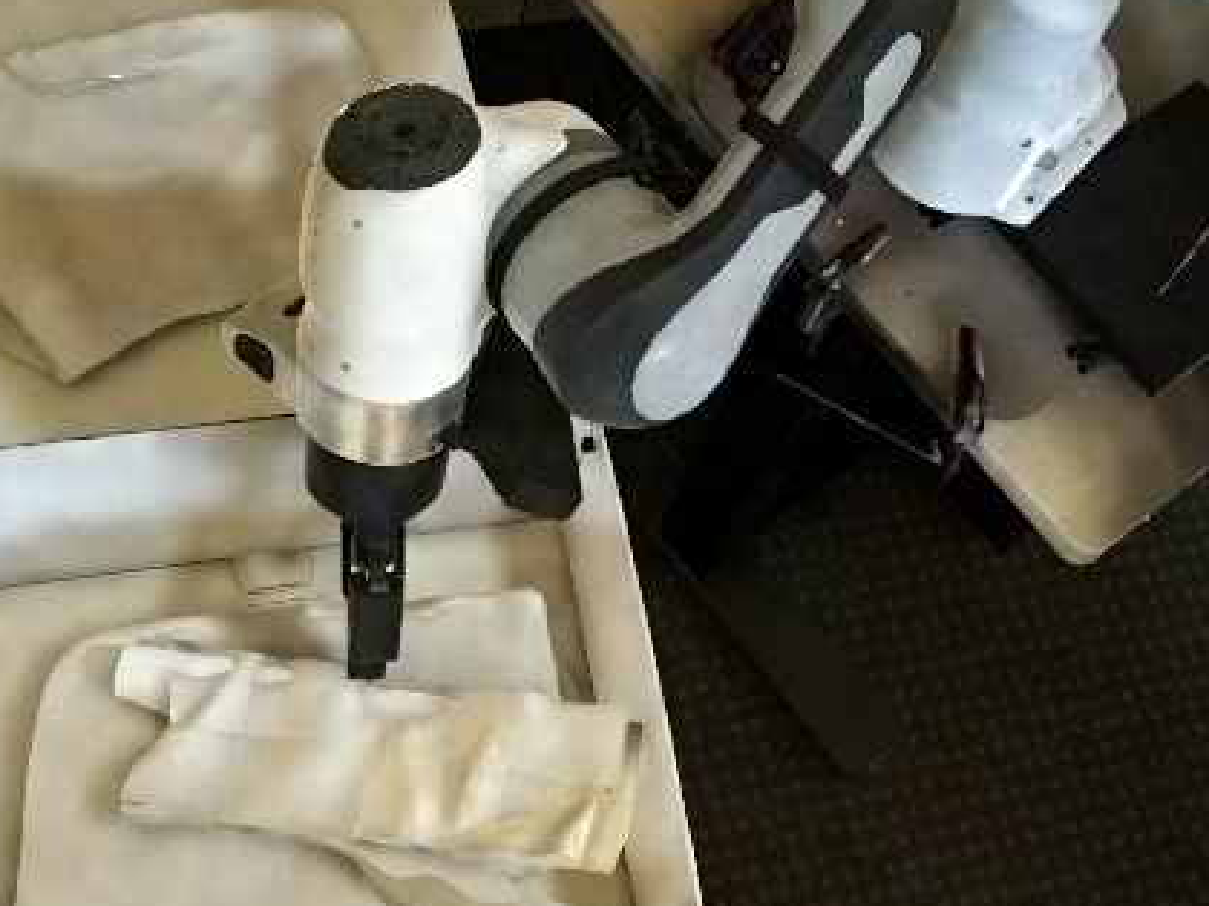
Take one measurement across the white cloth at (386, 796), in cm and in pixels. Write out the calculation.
Real size ≈ 27.6 cm
Opposite edges: (135, 758), (627, 834)
Size in pixels = √((627 - 135)² + (834 - 758)²) = 498 px
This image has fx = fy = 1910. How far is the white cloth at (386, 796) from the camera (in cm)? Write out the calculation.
Distance = focal length × real size / size in pixels = 1910 × 27.6 / 498 = 105.9 cm
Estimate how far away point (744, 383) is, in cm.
184.8
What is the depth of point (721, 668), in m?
2.244
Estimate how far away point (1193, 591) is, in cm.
237.4
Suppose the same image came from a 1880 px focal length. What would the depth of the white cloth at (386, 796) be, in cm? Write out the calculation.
Distance = focal length × real size / size in pixels = 1880 × 27.6 / 498 = 104.2 cm
